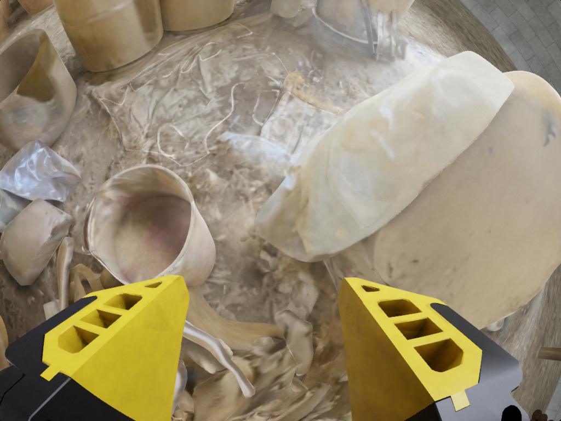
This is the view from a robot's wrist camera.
Measured from the camera, the closer of the clear plastic bag at pixel <17, 174> and the curved pale strip at pixel <197, 335> is the curved pale strip.
Looking through the camera, the crumpled flat sheet at pixel <212, 80> is about 0.55 m away.
Taking depth into account, the spot at pixel <484, 142> and the curved pale strip at pixel <197, 335> are 0.44 m apart.
The direct distance between the off-white cup at pixel <148, 234> and the clear plastic bag at pixel <17, 174> works out to 0.36 m.
